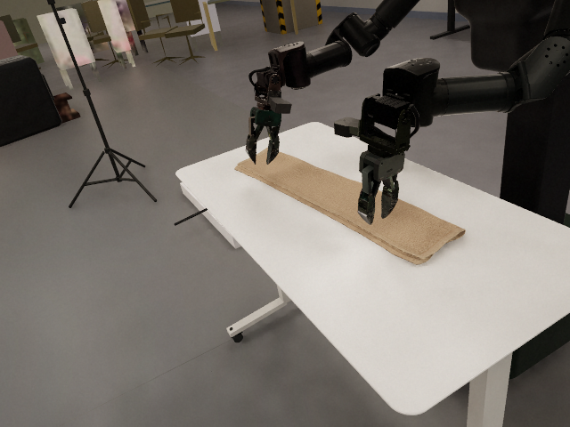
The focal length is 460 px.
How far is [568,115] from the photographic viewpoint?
1.411 meters

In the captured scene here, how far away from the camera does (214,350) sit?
192.6 cm

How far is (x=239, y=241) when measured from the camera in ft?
3.824

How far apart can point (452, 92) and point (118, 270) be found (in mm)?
2152

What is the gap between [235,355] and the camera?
1886mm

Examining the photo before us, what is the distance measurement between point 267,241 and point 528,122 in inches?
36.54

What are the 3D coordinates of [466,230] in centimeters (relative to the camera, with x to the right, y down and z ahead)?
(41.6, 4.0, 105.2)

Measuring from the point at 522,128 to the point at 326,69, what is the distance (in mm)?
656

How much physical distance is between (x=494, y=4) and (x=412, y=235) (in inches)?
24.81

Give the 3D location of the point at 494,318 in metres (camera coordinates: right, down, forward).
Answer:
(0.375, 0.189, 0.819)

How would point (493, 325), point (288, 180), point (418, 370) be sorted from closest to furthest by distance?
1. point (418, 370)
2. point (493, 325)
3. point (288, 180)

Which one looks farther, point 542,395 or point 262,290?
point 262,290

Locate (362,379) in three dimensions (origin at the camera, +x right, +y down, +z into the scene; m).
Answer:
(0.287, 0.611, 1.685)

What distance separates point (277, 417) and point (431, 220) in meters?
0.952

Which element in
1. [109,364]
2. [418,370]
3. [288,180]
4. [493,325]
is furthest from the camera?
[109,364]

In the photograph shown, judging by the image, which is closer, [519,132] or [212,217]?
[519,132]

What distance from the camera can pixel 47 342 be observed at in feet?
7.042

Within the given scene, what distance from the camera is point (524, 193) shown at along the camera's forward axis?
155.2 cm

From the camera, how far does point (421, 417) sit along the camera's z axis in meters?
1.521

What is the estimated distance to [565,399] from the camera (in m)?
1.491

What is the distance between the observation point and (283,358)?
1.828 meters

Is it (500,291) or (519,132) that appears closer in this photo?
(500,291)

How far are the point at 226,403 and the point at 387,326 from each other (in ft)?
3.494
